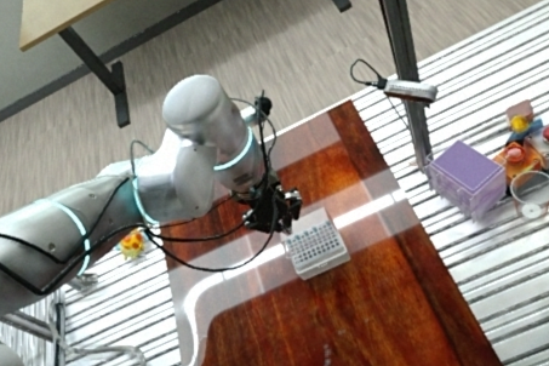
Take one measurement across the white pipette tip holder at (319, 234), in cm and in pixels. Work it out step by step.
Actual span ≈ 12.2 cm
Edges: (286, 256), (339, 232)
Apparent span = √((339 − 286)² + (256 − 232)²) = 58 px
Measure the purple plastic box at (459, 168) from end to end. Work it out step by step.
Actual span ≈ 16.9 cm
Edges: (435, 150), (500, 199)
Apparent span = √((500 − 435)² + (199 − 150)²) = 81 px
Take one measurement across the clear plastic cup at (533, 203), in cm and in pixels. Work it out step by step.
Actual span ≈ 10.4 cm
Edges: (533, 170), (533, 222)
Apparent span = 222 − 170 = 52 px
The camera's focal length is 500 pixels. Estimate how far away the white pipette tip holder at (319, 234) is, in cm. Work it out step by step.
Distance from the camera = focal length × actual span ÷ apparent span = 500 × 12.2 ÷ 58 = 105.2 cm
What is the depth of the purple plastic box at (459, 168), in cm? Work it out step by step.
Distance from the camera = focal length × actual span ÷ apparent span = 500 × 16.9 ÷ 81 = 104.3 cm
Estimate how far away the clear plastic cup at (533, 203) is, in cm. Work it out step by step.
Distance from the camera = focal length × actual span ÷ apparent span = 500 × 10.4 ÷ 52 = 100.0 cm
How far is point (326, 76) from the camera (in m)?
2.50
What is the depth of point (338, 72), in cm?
248.5
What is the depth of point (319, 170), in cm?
126.5
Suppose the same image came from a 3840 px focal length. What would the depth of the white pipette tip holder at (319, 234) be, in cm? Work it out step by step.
Distance from the camera = focal length × actual span ÷ apparent span = 3840 × 12.2 ÷ 58 = 807.7 cm
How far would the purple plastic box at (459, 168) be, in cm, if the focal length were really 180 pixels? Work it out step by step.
Distance from the camera = focal length × actual span ÷ apparent span = 180 × 16.9 ÷ 81 = 37.6 cm
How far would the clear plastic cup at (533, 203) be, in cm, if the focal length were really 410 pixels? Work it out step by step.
Distance from the camera = focal length × actual span ÷ apparent span = 410 × 10.4 ÷ 52 = 82.0 cm
